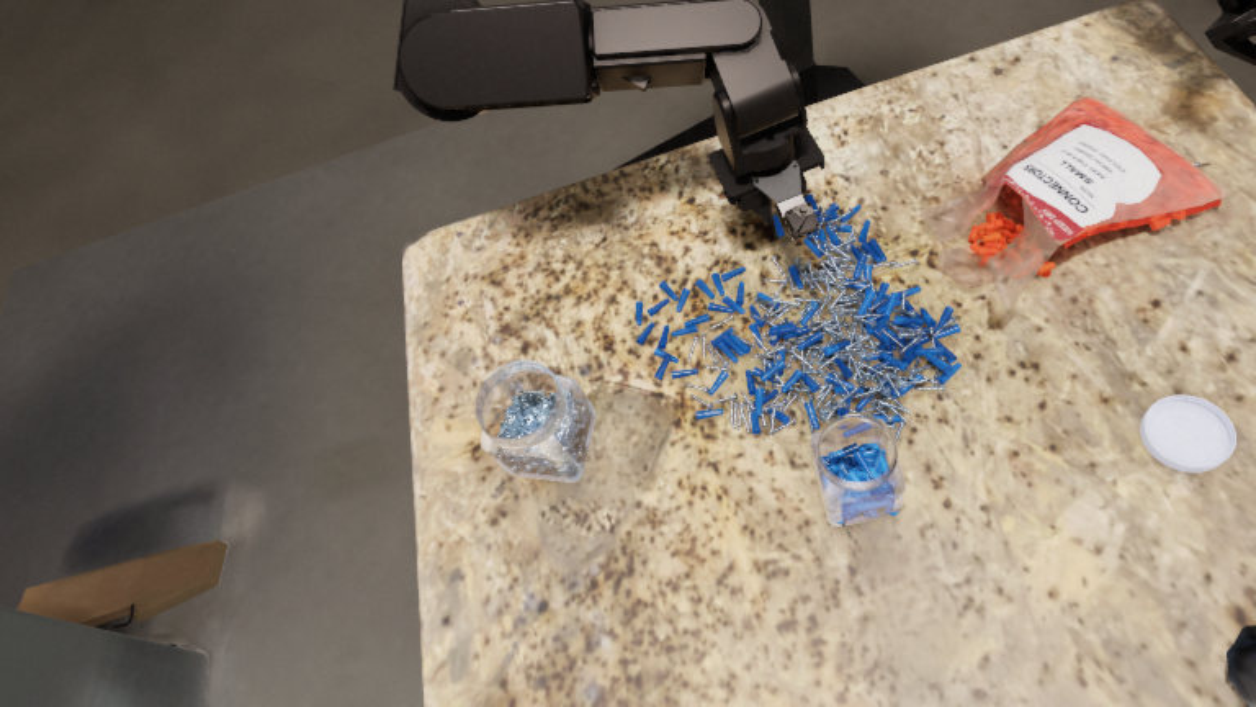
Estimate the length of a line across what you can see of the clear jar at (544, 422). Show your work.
Physical size ~ 12.4 cm
Opposite edges: (475, 408), (591, 432)
Size in the image = sqrt((591 - 475)**2 + (432 - 408)**2) = 118 px
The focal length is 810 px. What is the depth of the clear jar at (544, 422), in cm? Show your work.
Distance = focal length * physical size / size in the image = 810 * 12.4 / 118 = 85.1 cm
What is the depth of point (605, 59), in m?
0.724
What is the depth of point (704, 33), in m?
0.709
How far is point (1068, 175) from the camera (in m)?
0.790
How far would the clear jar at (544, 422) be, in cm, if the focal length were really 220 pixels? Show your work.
Distance = focal length * physical size / size in the image = 220 * 12.4 / 118 = 23.1 cm
